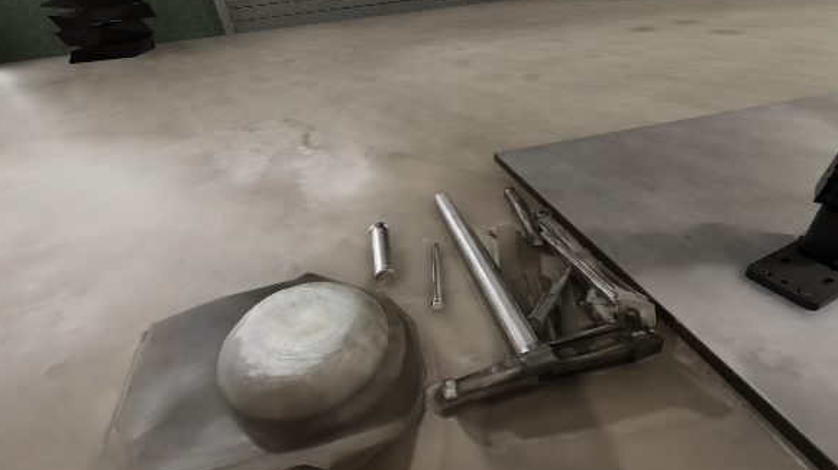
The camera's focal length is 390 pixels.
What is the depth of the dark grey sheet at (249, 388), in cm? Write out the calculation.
True size ≈ 27.9 cm
Opposite edges: (118, 414), (423, 354)
Size in the image = √((423 - 118)² + (414 - 354)²) = 311 px
Distance from the camera = focal length × true size / size in the image = 390 × 27.9 / 311 = 35.0 cm
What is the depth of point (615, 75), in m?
1.202
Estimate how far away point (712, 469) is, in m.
0.299
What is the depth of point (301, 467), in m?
0.328
